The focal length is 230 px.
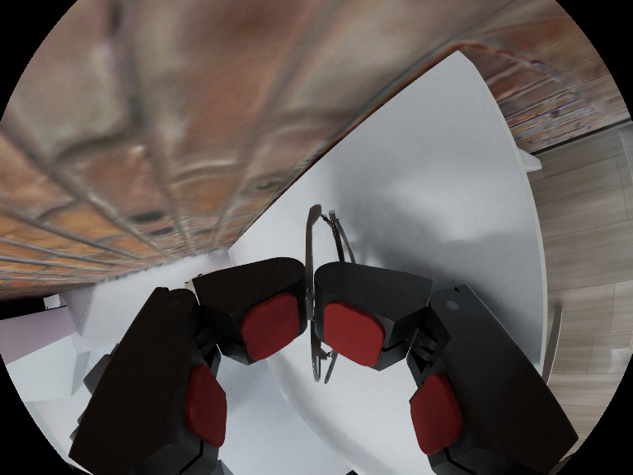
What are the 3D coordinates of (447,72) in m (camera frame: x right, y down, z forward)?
(0.059, -0.074, 0.074)

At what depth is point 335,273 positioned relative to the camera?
109mm

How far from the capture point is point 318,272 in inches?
4.31

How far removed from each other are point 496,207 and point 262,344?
120 millimetres

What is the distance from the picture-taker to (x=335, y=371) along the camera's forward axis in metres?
0.255

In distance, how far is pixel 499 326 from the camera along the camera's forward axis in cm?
6.7

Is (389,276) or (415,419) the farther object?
(389,276)

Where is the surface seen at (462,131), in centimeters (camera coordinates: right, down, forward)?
(6.4, -4.6, 8.0)

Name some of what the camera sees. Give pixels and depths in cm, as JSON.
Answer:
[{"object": "thin frame glasses", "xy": [337, 232], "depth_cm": 13.8}]

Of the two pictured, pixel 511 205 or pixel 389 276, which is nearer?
pixel 511 205

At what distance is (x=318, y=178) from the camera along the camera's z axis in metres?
0.184

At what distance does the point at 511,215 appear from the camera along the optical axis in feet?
0.233

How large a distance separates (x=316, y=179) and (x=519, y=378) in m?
0.183

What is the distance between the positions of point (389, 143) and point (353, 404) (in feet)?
0.957

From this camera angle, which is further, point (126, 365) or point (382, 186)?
point (382, 186)

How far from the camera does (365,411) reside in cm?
21.8

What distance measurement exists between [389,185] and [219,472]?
30.66 inches

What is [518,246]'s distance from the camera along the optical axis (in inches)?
2.78
